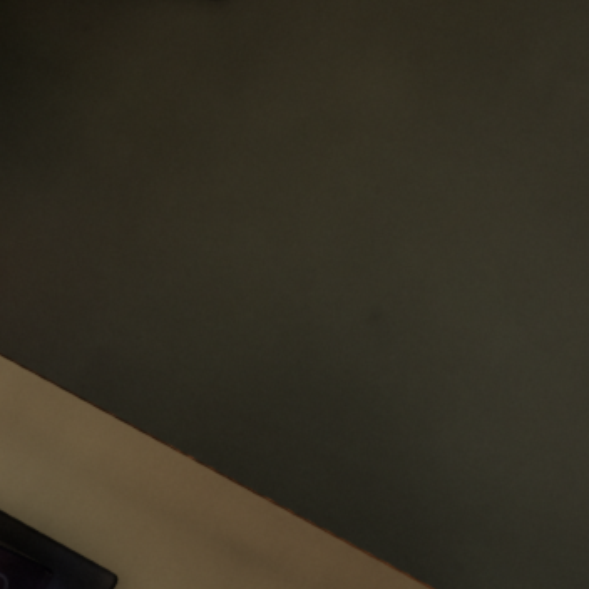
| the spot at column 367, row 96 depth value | 100.7 cm. |
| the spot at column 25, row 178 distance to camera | 104.6 cm. |
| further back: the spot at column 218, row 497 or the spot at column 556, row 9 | The spot at column 556, row 9. |
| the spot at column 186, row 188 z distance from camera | 101.2 cm. |
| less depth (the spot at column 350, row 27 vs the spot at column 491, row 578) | The spot at column 491, row 578. |
